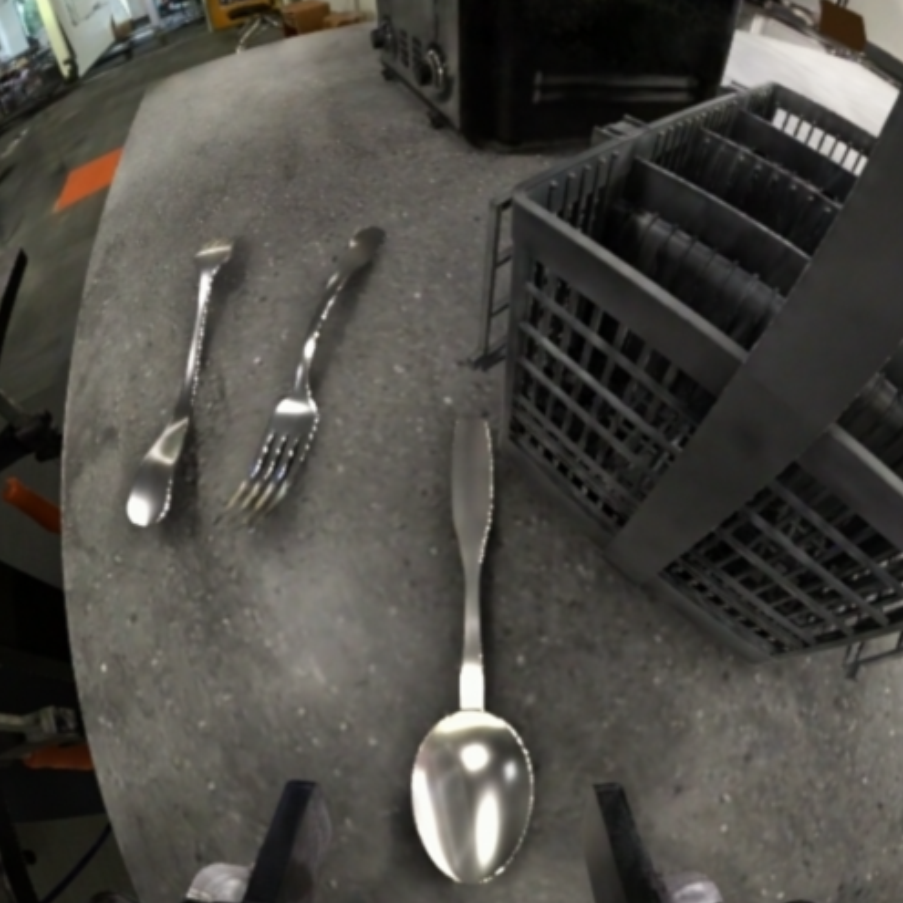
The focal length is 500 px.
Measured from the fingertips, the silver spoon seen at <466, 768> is 50 millimetres away.
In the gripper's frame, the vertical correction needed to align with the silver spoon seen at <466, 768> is 29 millimetres down.
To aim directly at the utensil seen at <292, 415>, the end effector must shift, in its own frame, up.
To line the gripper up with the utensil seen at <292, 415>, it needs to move 73 millimetres left.
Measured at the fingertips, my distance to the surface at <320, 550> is 108 millimetres.
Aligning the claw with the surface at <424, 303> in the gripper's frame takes 19 millimetres left and 132 millimetres up.
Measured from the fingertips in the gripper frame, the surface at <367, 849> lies 30 millimetres left, 56 millimetres down and 22 millimetres forward.
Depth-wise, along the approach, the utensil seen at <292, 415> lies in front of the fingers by 124 millimetres.
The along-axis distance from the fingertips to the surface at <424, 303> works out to 168 millimetres.
